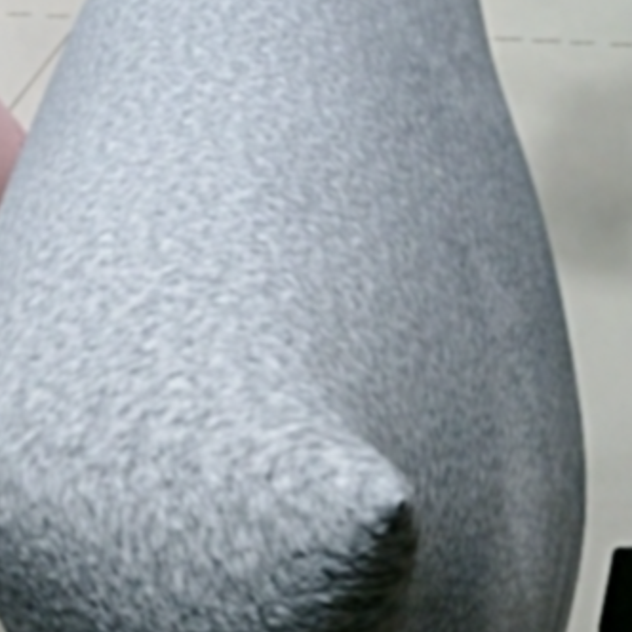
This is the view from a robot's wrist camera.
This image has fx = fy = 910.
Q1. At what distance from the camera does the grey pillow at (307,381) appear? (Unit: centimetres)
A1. 6.9 centimeters

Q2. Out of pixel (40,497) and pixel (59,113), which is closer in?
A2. Pixel (40,497)

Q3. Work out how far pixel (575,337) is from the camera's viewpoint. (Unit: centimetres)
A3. 60.7 centimeters

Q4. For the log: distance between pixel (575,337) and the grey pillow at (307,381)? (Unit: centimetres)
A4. 56.2 centimeters

